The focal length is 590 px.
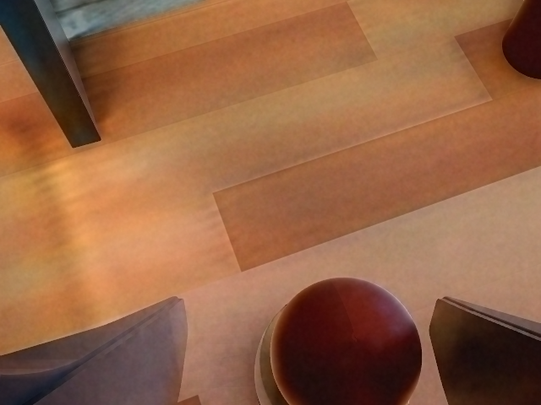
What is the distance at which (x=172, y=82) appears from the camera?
0.708 feet

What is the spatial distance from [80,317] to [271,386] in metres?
0.069

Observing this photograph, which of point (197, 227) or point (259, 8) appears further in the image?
point (259, 8)

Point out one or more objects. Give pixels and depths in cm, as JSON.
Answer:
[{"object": "dark red pawn", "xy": [348, 331], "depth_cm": 10.9}]

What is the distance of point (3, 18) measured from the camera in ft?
0.491

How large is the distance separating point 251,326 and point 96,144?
0.083 m

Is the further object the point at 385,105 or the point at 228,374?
the point at 385,105

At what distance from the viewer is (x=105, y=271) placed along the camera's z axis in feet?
0.615

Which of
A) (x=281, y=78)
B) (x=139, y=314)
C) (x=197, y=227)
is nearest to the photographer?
(x=139, y=314)

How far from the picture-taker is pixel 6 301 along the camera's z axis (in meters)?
0.183

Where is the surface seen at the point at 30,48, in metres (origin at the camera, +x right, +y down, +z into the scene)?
(-0.065, -0.042, 0.161)

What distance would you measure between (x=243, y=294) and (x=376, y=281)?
42 millimetres

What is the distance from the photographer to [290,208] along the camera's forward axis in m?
0.197

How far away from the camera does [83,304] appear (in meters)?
0.183

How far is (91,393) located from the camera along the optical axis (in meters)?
0.069

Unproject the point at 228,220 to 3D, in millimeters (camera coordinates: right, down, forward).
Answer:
(-14, 6, 195)

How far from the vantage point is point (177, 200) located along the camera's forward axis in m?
0.197

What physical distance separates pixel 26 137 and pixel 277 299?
10.5 cm
